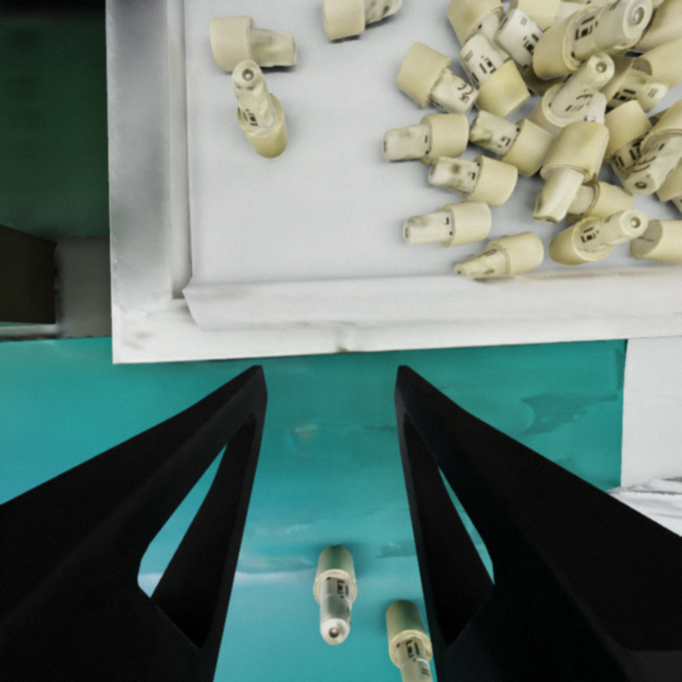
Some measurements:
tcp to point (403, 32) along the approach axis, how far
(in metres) ~0.157 metres
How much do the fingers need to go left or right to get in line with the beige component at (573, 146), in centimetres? Right 10.5 centimetres
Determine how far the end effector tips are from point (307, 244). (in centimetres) ~9.4 centimetres
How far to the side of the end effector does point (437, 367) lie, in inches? Right 2.3 inches
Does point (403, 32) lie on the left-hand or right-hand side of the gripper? Right
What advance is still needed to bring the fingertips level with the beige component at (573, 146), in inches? ~3.3 inches
